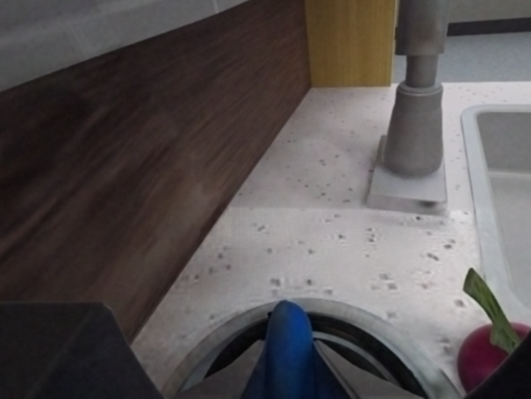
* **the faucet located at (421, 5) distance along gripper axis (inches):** 2
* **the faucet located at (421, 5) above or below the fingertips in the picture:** above
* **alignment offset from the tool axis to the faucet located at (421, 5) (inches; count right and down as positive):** (+2, -4)
